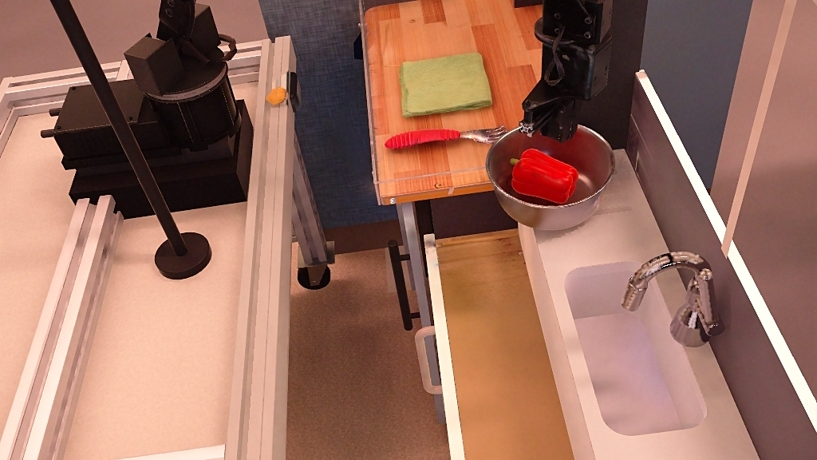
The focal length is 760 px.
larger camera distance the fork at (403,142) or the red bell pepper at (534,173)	the fork
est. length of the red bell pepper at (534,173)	6.1 cm
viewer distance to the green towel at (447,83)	90.5 cm
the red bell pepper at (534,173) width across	4.0 cm
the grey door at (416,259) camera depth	88.2 cm
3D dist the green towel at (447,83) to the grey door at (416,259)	21.2 cm
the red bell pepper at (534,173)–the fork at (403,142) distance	18.1 cm
